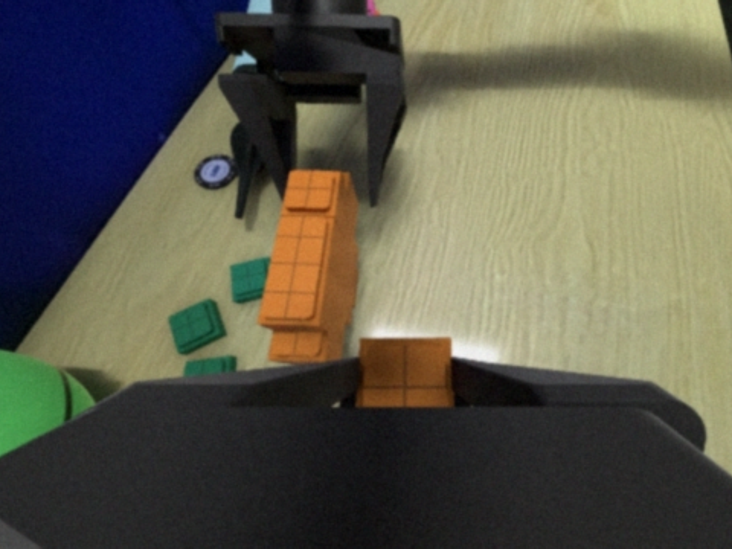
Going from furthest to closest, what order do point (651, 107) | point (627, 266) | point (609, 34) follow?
point (609, 34), point (651, 107), point (627, 266)

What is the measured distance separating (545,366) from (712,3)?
1.771 feet

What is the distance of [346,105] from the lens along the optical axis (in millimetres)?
331

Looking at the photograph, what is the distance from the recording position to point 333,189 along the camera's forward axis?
185 millimetres

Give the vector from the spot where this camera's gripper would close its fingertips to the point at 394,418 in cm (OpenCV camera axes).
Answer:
(-1.4, -2.2, -7.9)

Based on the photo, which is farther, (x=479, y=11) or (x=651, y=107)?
(x=479, y=11)

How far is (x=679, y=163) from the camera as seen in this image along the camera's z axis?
0.808 ft

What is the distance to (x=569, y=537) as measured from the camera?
0.062 ft

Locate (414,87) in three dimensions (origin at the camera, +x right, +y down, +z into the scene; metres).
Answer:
(0.060, -0.208, 0.329)

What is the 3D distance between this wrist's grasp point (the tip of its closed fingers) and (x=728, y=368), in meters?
0.27

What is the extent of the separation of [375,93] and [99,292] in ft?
0.91

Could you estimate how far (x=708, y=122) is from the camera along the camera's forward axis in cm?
25.7

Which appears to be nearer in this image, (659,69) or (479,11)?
(659,69)

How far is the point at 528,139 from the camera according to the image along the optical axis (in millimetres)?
282

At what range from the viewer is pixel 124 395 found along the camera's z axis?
42 mm

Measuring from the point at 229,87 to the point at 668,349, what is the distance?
1.152ft

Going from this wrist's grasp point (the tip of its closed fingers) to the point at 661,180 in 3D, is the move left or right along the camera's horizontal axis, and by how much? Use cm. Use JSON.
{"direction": "right", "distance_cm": 27.1}

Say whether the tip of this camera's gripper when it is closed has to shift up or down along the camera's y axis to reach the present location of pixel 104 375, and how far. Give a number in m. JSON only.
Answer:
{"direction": "down", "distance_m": 0.039}

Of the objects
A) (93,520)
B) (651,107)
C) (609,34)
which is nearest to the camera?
(93,520)

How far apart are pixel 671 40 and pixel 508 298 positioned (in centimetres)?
40.3

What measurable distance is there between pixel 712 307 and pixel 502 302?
0.17 metres

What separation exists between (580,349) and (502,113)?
0.25 m

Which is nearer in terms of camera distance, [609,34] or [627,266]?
[627,266]

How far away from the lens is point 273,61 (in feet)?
0.73

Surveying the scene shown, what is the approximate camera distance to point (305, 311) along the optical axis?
156 mm

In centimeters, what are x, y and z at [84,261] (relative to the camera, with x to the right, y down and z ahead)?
(-23.3, -1.1, 30.3)

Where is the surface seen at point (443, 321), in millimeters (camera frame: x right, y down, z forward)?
(66, 38, 233)
